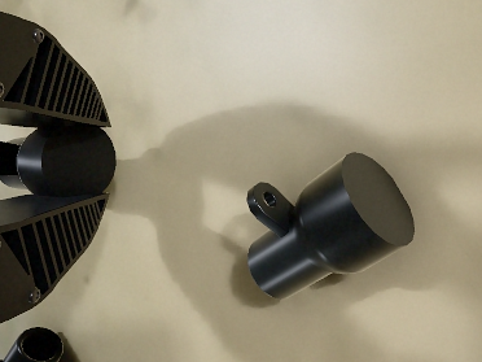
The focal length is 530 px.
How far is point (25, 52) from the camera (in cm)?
13.4
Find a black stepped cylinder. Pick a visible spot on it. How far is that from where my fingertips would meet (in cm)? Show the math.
Where the fingertips would meet: pixel (72, 160), depth ≈ 17.9 cm
Black stepped cylinder: pixel (49, 162), depth ≈ 16.4 cm
Ahead = object depth − fingertip depth = 16.4 − 17.9 = -1.5 cm
Right of the fingertips ≈ -0.1 cm
Down from the fingertips ≈ 0.0 cm
Distance = √(ahead² + right² + down²) = √((-1.5)² + (-0.1)² + 0.0²) = 1.5 cm
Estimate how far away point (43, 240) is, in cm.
14.3
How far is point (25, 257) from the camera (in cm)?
13.4
